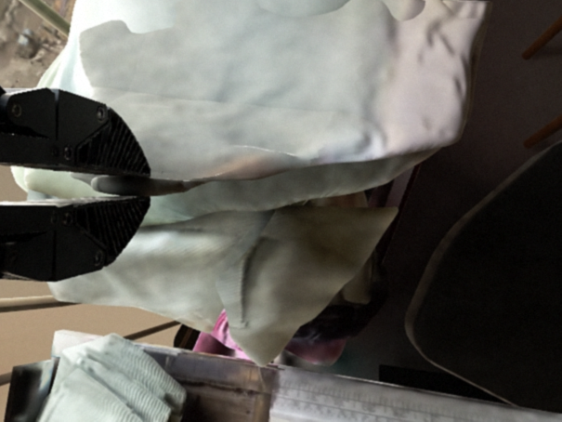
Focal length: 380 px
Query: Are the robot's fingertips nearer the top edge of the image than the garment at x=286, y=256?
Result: Yes.
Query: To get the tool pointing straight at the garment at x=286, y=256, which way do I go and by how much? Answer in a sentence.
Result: The planar move that aligns the end effector with the garment at x=286, y=256 is 8cm right and 5cm down.
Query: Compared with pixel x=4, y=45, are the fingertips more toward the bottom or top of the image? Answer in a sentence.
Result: The fingertips are nearer the bottom of the image than pixel x=4, y=45.
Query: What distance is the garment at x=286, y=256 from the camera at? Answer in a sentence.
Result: Measured from the camera, the garment at x=286, y=256 is 26cm away.
